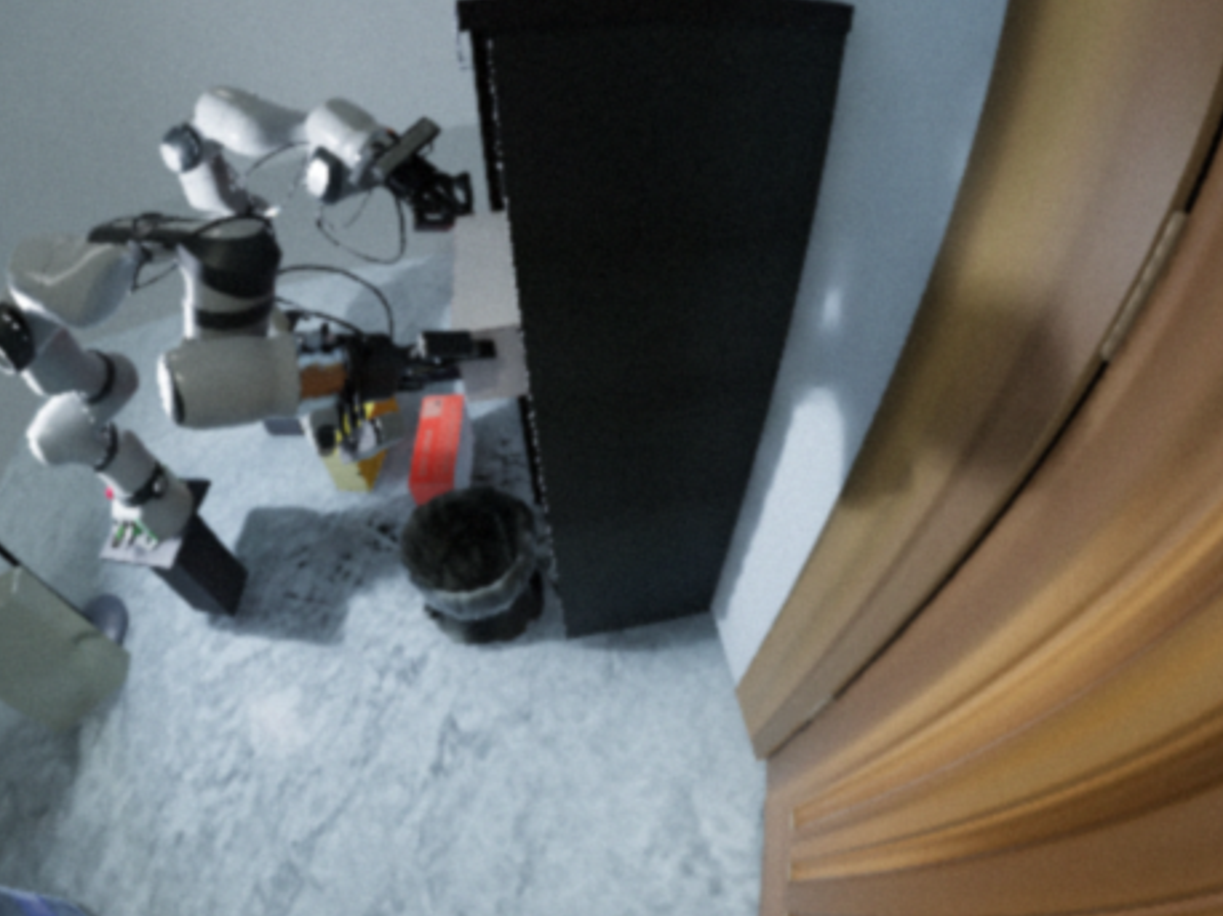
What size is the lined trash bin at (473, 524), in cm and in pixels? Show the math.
True size ≈ 33.8 cm
Edges: (463, 488), (477, 645)
Size in the image = √((477 − 463)² + (645 − 488)²) = 158 px
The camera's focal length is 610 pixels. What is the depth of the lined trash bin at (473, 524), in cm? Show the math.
Distance from the camera = focal length × true size ÷ size in the image = 610 × 33.8 ÷ 158 = 130.5 cm
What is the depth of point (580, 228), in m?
0.557
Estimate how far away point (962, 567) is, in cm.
46.9
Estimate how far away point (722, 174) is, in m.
0.536
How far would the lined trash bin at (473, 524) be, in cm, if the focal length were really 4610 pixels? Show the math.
Distance from the camera = focal length × true size ÷ size in the image = 4610 × 33.8 ÷ 158 = 986.2 cm
